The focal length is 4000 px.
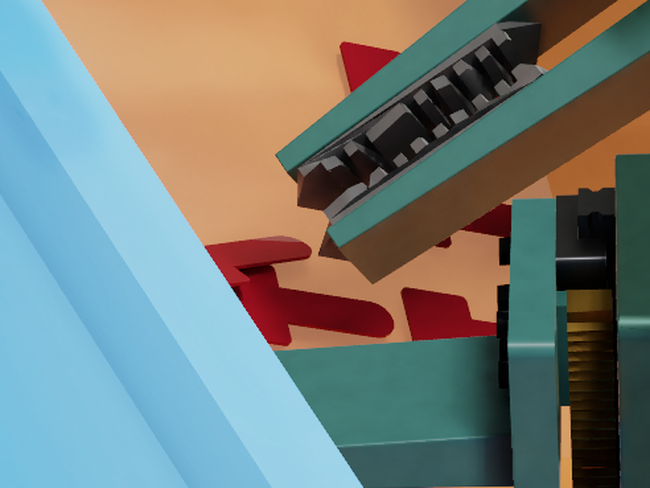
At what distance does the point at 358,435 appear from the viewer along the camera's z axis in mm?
532

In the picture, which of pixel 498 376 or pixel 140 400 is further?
pixel 498 376

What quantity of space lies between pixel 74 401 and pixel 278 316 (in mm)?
391

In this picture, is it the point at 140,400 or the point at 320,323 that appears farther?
the point at 320,323

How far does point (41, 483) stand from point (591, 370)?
9.07 inches

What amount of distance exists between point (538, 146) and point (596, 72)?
1.8 cm

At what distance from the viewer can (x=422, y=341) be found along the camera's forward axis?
1.804 ft

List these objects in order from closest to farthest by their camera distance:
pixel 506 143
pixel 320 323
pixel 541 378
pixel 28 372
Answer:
pixel 28 372 → pixel 541 378 → pixel 506 143 → pixel 320 323

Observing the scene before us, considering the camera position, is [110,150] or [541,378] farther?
[541,378]

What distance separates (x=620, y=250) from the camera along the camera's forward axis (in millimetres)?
521

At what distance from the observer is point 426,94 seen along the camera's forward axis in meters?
0.673

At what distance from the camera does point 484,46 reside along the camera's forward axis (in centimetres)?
67.2

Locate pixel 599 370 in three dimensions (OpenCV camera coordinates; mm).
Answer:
(37, 17, 533)

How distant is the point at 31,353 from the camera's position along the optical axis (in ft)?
1.040

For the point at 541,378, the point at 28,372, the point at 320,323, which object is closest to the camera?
the point at 28,372

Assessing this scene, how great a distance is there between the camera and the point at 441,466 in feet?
1.744

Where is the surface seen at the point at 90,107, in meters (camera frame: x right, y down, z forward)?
(-0.019, -0.011, 0.324)

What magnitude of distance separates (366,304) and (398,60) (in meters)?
0.062

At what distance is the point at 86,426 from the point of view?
315 millimetres

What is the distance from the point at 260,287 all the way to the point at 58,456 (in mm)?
398

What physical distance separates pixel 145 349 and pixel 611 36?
1.174 ft

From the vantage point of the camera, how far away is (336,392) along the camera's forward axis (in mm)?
542

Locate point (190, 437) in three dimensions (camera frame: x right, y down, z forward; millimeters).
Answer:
(-10, 15, 313)
